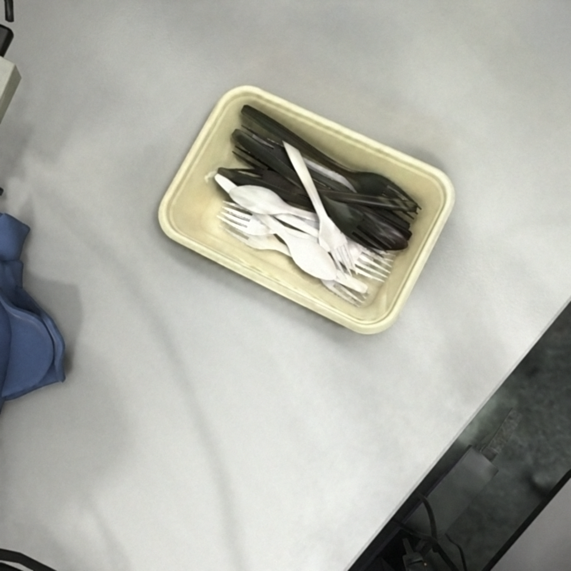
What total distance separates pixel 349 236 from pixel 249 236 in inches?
3.66

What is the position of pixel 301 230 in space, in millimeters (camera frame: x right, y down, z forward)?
(14, -50, 574)

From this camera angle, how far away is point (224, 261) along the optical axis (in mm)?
525

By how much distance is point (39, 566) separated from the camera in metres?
0.302

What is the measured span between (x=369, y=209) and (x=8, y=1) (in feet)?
1.036

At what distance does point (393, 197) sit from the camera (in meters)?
0.558

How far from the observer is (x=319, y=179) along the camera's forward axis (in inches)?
22.10

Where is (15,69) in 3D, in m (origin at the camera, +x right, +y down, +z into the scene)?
(-0.162, -0.130, 0.378)

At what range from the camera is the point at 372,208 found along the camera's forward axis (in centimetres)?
56.2

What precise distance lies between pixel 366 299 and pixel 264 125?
178 mm

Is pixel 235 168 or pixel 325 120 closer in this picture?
pixel 325 120

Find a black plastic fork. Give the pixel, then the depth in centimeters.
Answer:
[340,214], 54.8 centimeters

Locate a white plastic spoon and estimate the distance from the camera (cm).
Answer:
(306, 258), 54.4 cm

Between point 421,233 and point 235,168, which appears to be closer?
point 421,233

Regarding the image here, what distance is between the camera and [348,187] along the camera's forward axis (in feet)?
1.869

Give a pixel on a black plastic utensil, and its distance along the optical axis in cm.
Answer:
(305, 202), 56.2 cm

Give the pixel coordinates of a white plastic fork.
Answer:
(257, 228)

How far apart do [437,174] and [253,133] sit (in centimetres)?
16.8

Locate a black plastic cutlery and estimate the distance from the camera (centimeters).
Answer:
[372,179], 55.4 centimeters

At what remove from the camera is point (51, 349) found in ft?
1.783

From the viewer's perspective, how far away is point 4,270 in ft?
1.808
